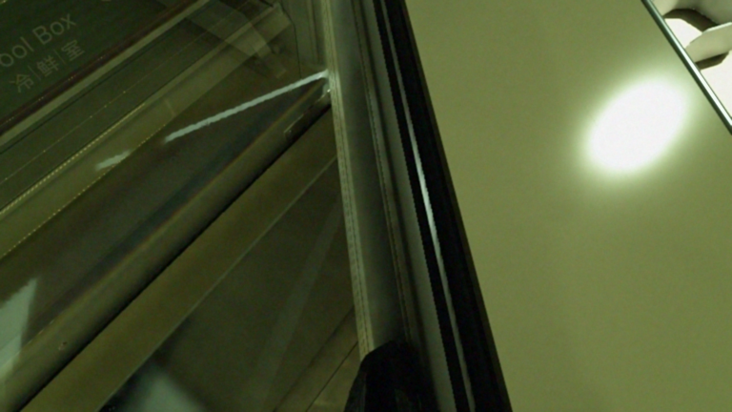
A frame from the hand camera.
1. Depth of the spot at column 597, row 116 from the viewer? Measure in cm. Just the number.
8.0
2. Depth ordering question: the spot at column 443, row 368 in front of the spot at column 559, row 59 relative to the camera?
yes
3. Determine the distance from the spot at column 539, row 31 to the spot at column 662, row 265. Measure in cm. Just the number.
5.5
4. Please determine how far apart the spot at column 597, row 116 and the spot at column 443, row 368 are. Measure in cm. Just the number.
5.6
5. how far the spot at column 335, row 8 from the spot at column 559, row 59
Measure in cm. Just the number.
8.8
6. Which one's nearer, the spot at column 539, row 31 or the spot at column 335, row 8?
spot at column 539, row 31
